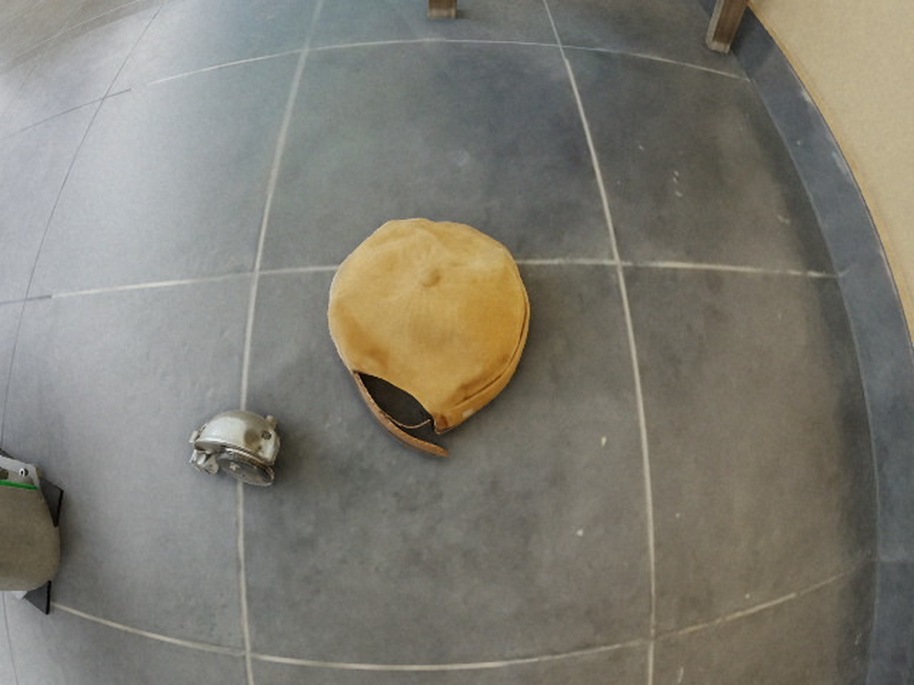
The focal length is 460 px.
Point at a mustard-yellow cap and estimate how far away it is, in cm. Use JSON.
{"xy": [432, 328], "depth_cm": 37.2}
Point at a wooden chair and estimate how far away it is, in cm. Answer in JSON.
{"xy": [730, 13], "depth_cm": 55.4}
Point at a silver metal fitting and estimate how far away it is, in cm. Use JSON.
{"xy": [249, 461], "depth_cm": 35.8}
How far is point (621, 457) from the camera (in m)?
0.42
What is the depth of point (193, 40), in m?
0.61
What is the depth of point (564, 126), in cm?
54.7
